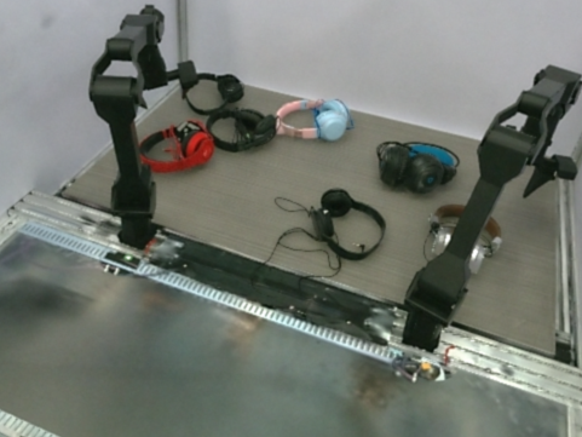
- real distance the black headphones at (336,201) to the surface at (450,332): 0.37 meters
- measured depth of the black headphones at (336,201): 1.28 meters
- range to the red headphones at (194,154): 1.36 meters
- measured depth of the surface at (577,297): 1.25 meters
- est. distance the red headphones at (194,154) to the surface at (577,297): 0.92 meters
